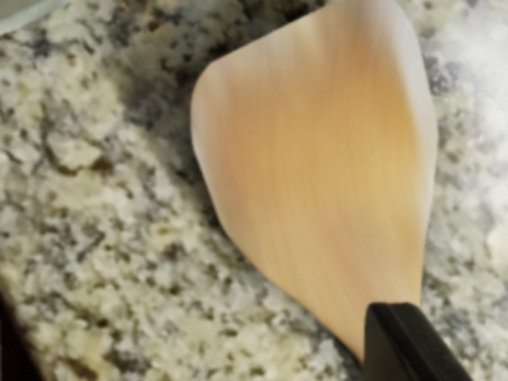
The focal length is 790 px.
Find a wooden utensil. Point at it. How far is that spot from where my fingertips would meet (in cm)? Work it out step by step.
Where the fingertips would meet: at (184, 374), depth ≈ 10.6 cm
Wooden utensil: at (313, 200), depth ≈ 28.9 cm
Ahead = object depth - fingertip depth = 28.9 - 10.6 = 18.3 cm
Right of the fingertips ≈ 4.3 cm
Down from the fingertips ≈ -0.4 cm
Straight-line distance = √(ahead² + right² + down²) = √(18.3² + 4.3² + (-0.4)²) = 18.8 cm
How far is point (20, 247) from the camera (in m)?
0.293
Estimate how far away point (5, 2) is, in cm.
18.7
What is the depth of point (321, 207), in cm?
29.0
